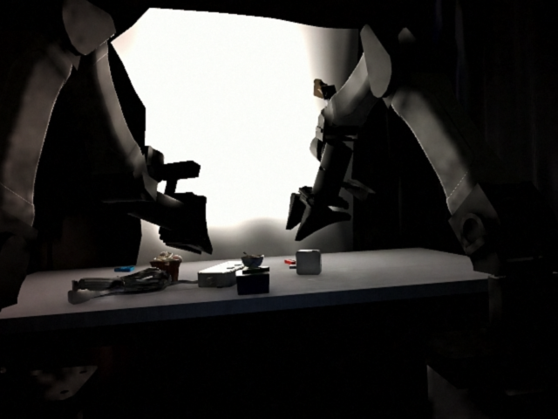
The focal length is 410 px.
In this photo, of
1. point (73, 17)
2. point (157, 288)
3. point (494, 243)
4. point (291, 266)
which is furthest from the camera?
point (291, 266)

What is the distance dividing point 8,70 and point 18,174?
0.340 ft

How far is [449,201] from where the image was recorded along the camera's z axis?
1.460ft

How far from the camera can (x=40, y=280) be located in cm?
104.7

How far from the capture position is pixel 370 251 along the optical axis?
1.325 m

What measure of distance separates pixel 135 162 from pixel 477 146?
18.37 inches

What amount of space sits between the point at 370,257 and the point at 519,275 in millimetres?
802

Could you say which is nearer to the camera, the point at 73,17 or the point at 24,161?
the point at 24,161

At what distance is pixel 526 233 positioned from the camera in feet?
1.242

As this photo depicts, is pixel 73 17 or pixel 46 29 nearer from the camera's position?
pixel 46 29

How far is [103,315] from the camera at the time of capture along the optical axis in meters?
0.678

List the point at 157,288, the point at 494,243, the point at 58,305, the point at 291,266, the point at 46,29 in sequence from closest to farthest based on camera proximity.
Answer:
1. the point at 494,243
2. the point at 46,29
3. the point at 58,305
4. the point at 157,288
5. the point at 291,266

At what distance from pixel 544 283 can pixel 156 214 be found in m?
0.580

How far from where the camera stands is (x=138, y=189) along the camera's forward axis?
635 millimetres

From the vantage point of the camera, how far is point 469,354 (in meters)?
0.353

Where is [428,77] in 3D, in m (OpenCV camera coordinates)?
(0.191, -0.168, 0.518)

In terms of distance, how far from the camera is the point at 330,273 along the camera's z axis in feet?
3.045

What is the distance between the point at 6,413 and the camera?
1.013ft

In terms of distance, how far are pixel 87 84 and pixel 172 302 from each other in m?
0.367

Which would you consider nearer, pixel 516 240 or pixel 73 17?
pixel 516 240

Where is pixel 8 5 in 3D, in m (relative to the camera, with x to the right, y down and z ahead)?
(-0.278, -0.209, 0.436)

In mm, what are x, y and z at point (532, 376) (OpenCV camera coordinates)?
(216, 143, 344)

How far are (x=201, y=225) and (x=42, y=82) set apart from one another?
1.428ft
